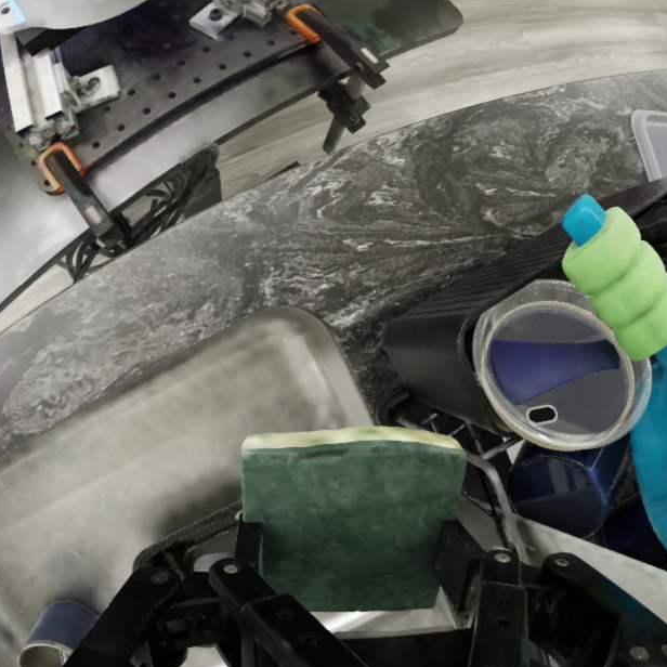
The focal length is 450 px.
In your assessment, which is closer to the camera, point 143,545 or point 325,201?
point 325,201

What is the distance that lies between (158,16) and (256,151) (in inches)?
34.67

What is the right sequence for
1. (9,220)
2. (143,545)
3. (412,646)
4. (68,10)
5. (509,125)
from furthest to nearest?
1. (143,545)
2. (509,125)
3. (9,220)
4. (68,10)
5. (412,646)

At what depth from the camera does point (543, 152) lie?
0.380m

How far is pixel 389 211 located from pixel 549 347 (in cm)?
18.7

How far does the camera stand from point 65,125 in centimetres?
29.8

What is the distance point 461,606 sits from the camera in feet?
0.396

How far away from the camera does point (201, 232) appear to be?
31.6 centimetres

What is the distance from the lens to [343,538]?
0.143m

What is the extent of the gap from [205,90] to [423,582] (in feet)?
1.257

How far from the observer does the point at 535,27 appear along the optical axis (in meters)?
1.409

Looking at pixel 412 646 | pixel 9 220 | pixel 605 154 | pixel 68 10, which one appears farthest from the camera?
pixel 605 154

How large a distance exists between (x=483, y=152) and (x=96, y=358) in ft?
1.179

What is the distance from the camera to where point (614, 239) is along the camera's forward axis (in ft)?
0.488

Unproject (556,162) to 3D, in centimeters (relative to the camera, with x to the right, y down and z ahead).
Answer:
(21.6, -16.8, 38.4)

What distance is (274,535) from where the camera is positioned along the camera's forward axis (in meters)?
0.139

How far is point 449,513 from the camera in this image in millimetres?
146

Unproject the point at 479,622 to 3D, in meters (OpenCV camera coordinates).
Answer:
(0.034, 0.059, 0.079)

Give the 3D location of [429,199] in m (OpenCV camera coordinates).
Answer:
(0.079, -0.109, 0.354)

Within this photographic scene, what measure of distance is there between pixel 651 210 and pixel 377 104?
121.0 centimetres

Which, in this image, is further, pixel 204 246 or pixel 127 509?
pixel 127 509

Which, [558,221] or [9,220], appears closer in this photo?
[9,220]

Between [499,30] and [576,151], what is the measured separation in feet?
4.663
